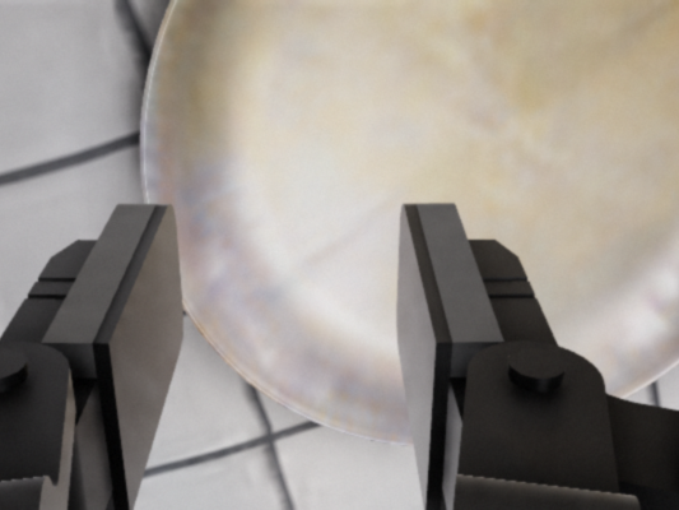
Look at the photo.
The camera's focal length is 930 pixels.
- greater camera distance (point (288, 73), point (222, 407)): Point (222, 407).
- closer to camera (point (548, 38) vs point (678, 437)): Point (678, 437).
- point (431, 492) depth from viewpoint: 0.098 m.
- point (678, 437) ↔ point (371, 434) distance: 0.126 m.
